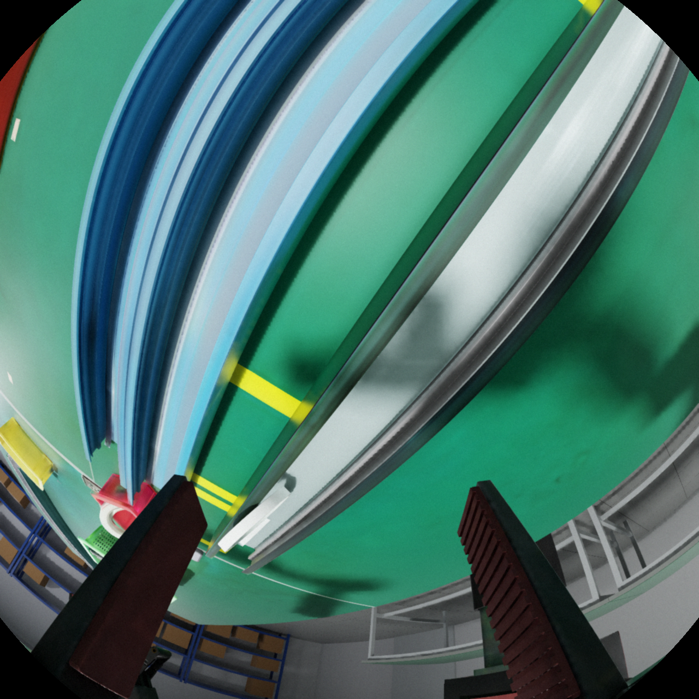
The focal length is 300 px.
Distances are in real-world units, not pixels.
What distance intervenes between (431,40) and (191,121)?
4.46 inches

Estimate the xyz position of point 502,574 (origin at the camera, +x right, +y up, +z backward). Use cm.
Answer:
(3.7, -5.4, -5.2)

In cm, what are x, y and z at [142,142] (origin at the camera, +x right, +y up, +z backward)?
(-12.4, 12.5, -12.2)

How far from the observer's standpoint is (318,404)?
6.11 inches

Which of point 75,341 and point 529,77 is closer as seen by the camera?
point 529,77

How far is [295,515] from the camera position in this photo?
288mm

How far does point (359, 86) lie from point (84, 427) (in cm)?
33.6

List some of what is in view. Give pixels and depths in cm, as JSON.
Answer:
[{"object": "silver metal rail", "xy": [384, 388], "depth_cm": 19.8}, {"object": "white tape roll", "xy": [259, 515], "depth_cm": 20.1}, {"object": "yellow container", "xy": [19, 441], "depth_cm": 33.0}, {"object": "blue rail", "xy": [184, 313], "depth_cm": 18.6}]

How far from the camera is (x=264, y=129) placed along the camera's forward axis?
0.128 meters

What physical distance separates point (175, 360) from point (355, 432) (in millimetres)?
149

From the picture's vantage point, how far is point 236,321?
0.448 feet

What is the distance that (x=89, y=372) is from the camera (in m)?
0.196

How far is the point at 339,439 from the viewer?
0.225 meters

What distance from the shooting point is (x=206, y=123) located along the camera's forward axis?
0.305ft

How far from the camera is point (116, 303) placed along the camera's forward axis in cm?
18.7

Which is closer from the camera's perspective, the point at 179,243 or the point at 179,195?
the point at 179,195

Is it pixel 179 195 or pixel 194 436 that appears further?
pixel 194 436

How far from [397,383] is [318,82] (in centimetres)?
18.6
